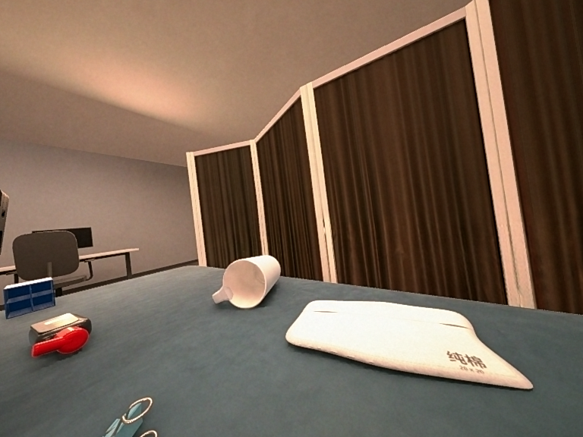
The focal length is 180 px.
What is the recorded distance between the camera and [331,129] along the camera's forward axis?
29.57 inches

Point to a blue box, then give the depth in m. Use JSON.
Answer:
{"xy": [26, 295], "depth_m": 0.443}

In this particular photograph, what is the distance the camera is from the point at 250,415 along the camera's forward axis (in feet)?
0.42

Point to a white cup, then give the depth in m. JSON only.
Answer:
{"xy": [252, 274], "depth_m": 0.396}

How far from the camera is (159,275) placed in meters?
0.66

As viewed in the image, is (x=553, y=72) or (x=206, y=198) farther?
(x=206, y=198)

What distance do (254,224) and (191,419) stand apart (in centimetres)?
111.5

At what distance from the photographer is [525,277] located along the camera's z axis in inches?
19.81

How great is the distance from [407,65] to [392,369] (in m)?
0.87

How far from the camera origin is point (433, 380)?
0.14 m

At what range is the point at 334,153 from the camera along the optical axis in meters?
0.75

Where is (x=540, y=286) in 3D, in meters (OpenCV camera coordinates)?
(0.672, 0.183, 0.485)

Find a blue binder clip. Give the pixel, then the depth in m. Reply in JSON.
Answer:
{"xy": [125, 429], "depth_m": 0.119}

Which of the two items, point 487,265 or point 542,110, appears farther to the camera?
point 487,265

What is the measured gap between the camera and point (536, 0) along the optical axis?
43.9 centimetres

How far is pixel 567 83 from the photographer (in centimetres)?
41.3

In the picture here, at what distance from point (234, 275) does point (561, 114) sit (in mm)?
828

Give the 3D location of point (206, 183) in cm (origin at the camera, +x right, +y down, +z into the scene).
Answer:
(-60.9, -25.2, 128.3)

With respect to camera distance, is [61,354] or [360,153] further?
[360,153]

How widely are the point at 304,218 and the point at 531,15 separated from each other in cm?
85.0

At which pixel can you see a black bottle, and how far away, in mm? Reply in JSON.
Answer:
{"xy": [50, 330], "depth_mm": 236}
